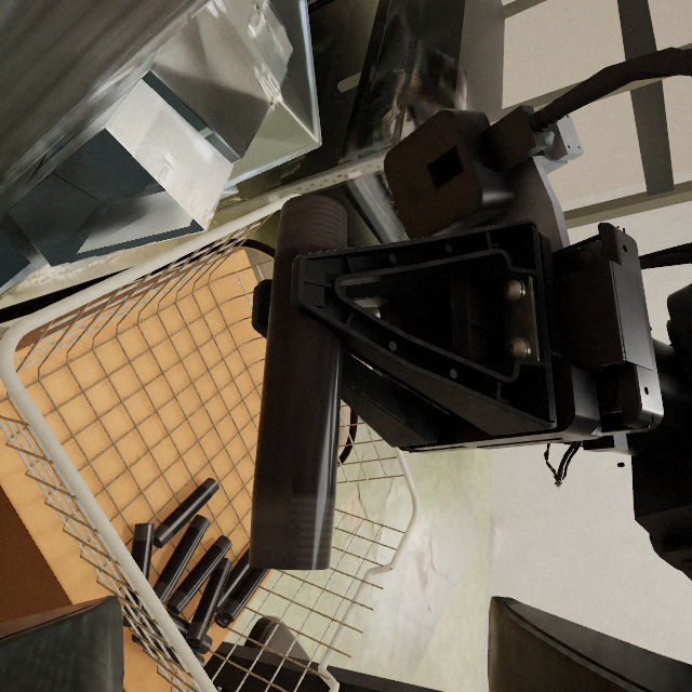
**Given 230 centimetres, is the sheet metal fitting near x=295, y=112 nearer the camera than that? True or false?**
true

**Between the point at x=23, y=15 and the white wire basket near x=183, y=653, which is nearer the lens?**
the white wire basket near x=183, y=653

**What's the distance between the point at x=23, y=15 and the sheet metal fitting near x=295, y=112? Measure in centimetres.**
48.4 centimetres

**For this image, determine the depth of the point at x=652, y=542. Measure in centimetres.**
25.0 centimetres

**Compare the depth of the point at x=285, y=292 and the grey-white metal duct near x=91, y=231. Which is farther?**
the grey-white metal duct near x=91, y=231

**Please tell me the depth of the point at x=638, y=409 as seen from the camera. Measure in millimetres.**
146 millimetres

